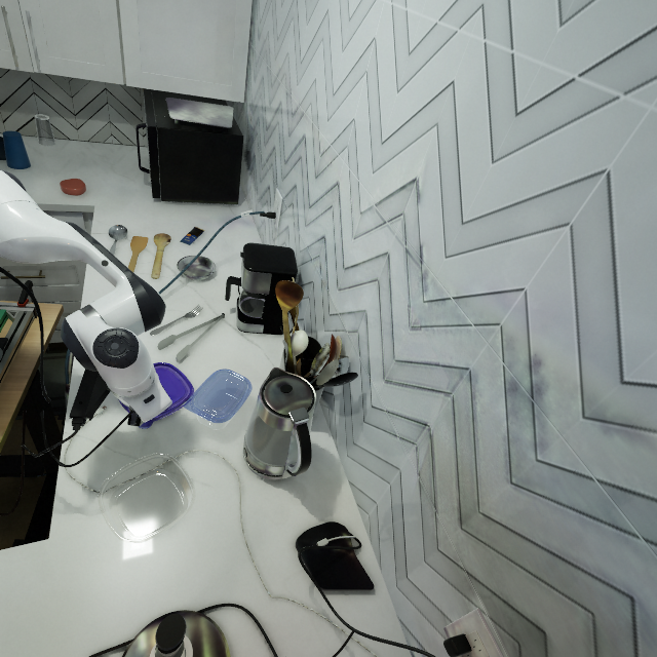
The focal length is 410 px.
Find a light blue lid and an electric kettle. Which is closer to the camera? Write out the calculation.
Light blue lid: pixel (223, 399), depth ≈ 102.8 cm
Electric kettle: pixel (288, 437), depth ≈ 87.6 cm
Comparison: 87.6 < 102.8
Closer to the camera: electric kettle
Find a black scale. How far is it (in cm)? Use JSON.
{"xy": [335, 573], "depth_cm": 84.7}
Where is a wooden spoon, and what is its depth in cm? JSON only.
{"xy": [292, 290], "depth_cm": 107.0}
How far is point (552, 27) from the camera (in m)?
0.44
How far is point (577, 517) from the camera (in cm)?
44.8
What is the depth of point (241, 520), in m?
0.89
